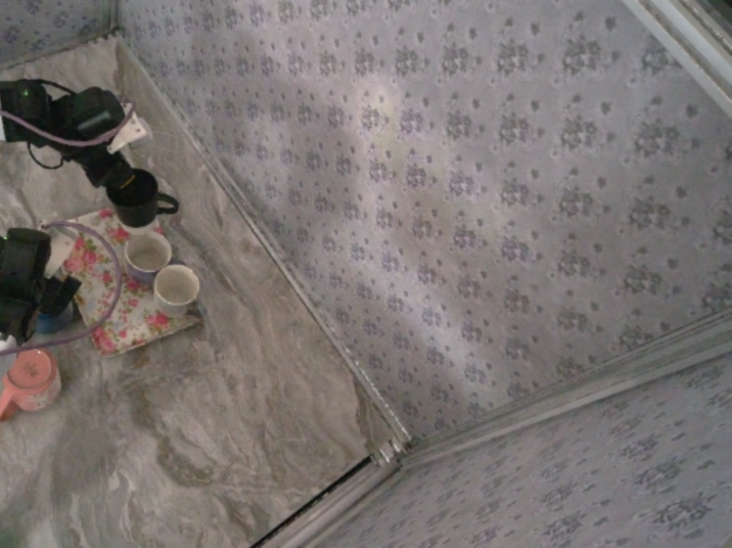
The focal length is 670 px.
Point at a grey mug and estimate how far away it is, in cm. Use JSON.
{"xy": [180, 290], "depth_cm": 132.5}
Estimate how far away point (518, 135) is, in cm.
81.4
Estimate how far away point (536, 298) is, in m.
0.917
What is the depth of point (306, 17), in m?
1.034
